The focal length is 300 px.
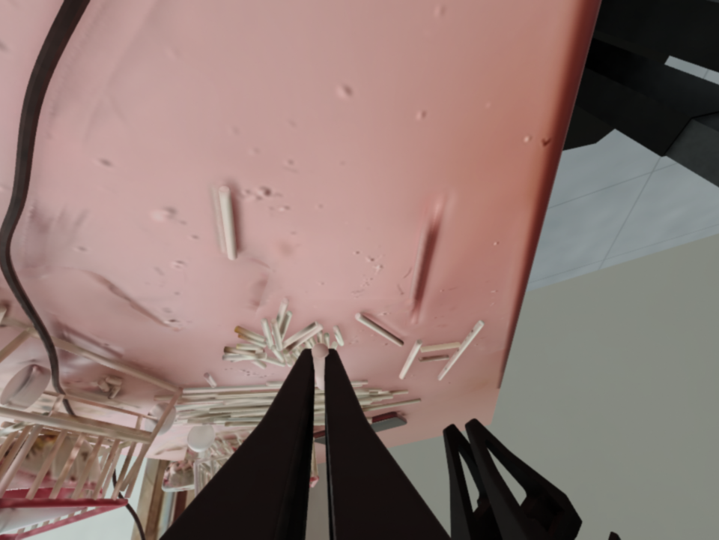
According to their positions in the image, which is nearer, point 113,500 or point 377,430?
point 113,500

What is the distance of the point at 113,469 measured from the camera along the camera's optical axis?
0.815ft

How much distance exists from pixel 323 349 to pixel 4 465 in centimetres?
26.1

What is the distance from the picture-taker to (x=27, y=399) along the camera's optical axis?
7.09 inches

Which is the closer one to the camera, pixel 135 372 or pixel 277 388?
pixel 135 372

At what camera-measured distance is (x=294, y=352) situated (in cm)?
25.2

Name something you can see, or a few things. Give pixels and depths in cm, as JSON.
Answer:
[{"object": "dark cord", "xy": [21, 183], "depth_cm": 9.6}]

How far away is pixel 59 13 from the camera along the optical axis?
0.232 ft

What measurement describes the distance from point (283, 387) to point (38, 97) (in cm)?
11.4

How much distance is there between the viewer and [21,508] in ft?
0.538

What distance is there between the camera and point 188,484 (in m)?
0.391

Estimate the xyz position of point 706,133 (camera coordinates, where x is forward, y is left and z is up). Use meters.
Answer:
(0.382, -0.381, 0.153)

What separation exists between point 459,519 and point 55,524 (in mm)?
339

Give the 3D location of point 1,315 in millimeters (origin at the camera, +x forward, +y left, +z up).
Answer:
(149, 207, -26)

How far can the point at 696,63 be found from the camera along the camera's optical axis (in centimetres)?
37.4

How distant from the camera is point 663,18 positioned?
0.392m

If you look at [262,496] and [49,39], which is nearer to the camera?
[262,496]

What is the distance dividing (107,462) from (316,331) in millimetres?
199
